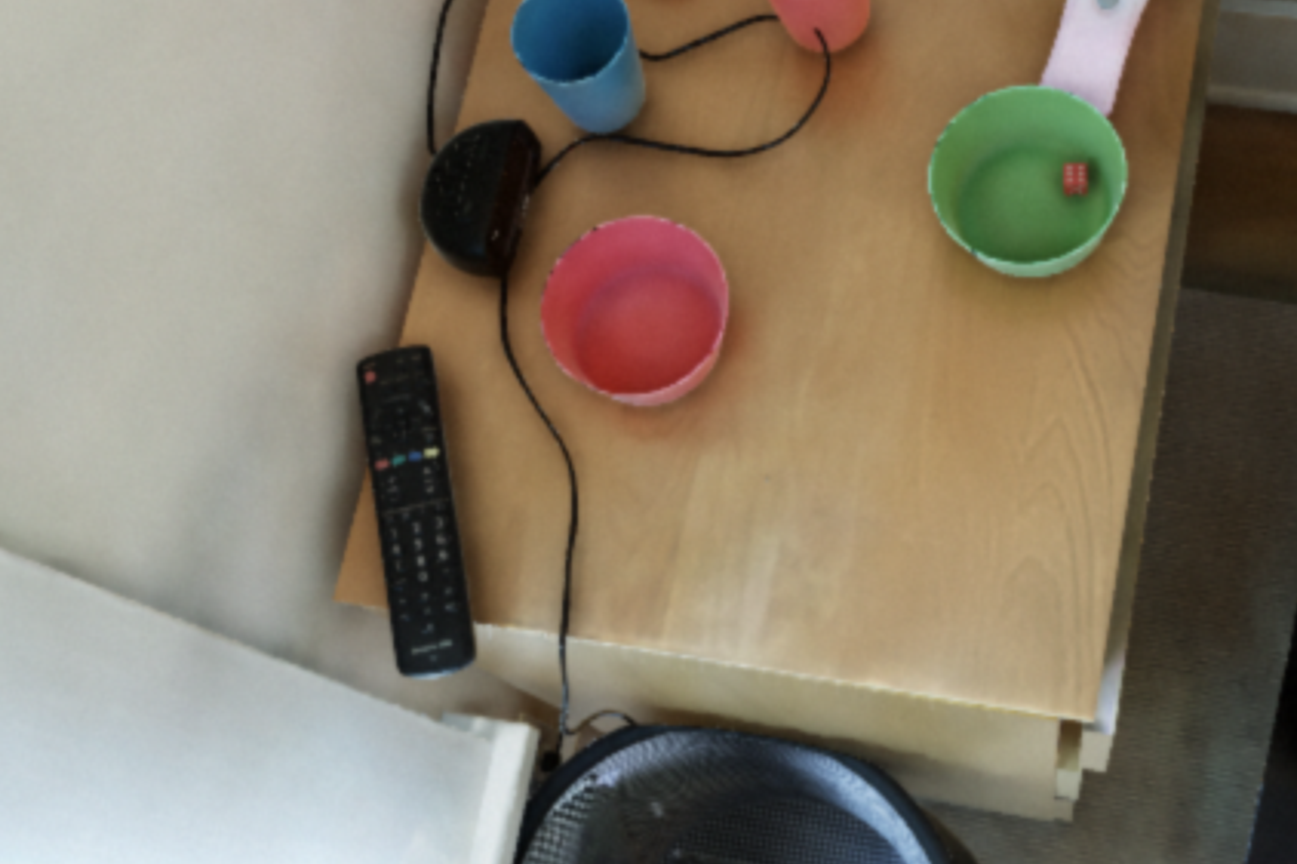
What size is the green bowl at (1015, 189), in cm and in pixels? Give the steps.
Real size ~ 11.6 cm
Edge pixels: (962, 244), (1096, 109)
Size in pixels = sqrt((1096 - 962)**2 + (244 - 109)**2) = 190 px
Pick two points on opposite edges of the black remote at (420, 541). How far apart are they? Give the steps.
Real size ~ 21.6 cm
Edge pixels: (394, 348), (439, 676)
Size in pixels = sqrt((439 - 394)**2 + (676 - 348)**2) = 331 px
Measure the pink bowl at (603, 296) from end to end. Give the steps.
Real size ~ 12.3 cm
Edge pixels: (634, 216), (634, 405)
Size in pixels = 405 - 216 = 189 px
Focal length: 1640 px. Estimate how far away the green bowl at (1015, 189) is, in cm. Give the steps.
Distance from the camera = focal length * real size / size in pixels = 1640 * 11.6 / 190 = 100.1 cm
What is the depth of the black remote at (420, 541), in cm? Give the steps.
Distance from the camera = focal length * real size / size in pixels = 1640 * 21.6 / 331 = 107.0 cm
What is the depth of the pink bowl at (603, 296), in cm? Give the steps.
Distance from the camera = focal length * real size / size in pixels = 1640 * 12.3 / 189 = 106.7 cm
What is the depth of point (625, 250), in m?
1.05
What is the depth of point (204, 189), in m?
0.87
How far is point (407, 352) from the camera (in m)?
1.04
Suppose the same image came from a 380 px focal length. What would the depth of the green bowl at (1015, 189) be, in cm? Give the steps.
Distance from the camera = focal length * real size / size in pixels = 380 * 11.6 / 190 = 23.2 cm
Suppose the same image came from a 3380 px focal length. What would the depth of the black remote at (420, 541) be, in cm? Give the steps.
Distance from the camera = focal length * real size / size in pixels = 3380 * 21.6 / 331 = 220.6 cm
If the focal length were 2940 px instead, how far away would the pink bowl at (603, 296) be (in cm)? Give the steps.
Distance from the camera = focal length * real size / size in pixels = 2940 * 12.3 / 189 = 191.3 cm
